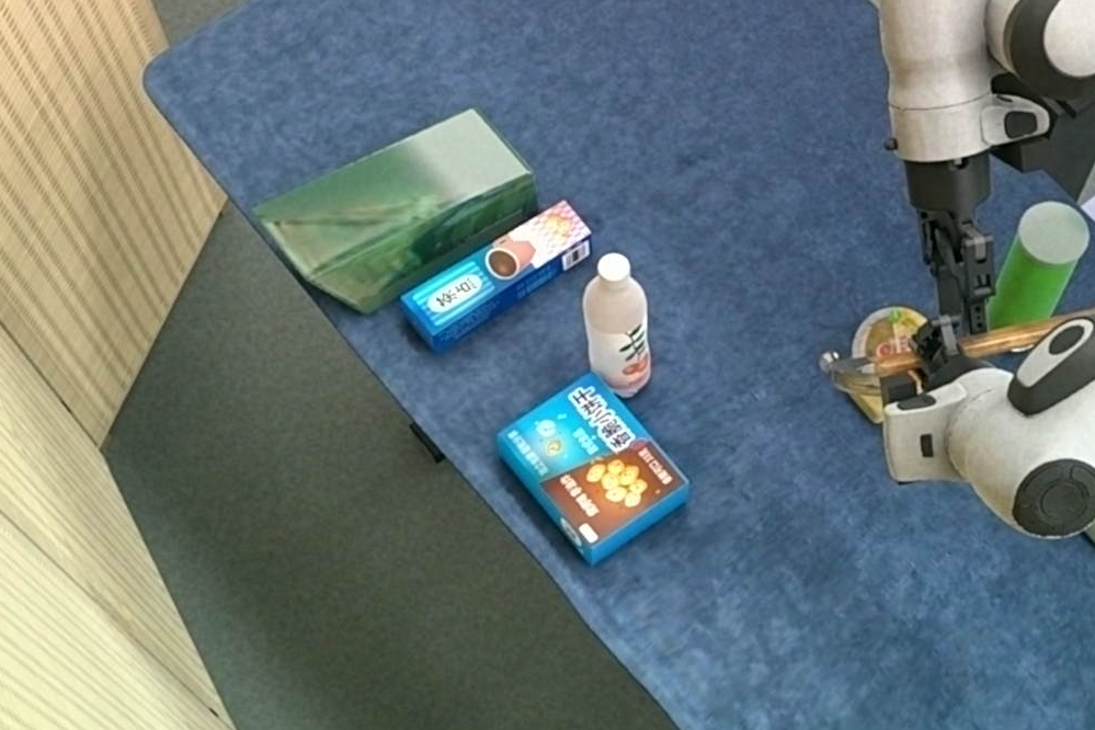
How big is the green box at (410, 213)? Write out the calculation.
Real span: about 27.3 cm
Opposite edges: (296, 267), (524, 161)
Span in the image = sqrt((524 - 296)^2 + (267 - 161)^2) = 251 px
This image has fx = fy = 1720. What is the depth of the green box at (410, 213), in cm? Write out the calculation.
Depth = focal length * real span / span in the image = 1720 * 27.3 / 251 = 187.1 cm
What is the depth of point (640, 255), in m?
1.936
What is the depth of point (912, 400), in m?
1.415
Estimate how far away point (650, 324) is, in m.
1.904
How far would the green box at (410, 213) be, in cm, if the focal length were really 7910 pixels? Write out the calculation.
Depth = focal length * real span / span in the image = 7910 * 27.3 / 251 = 860.3 cm
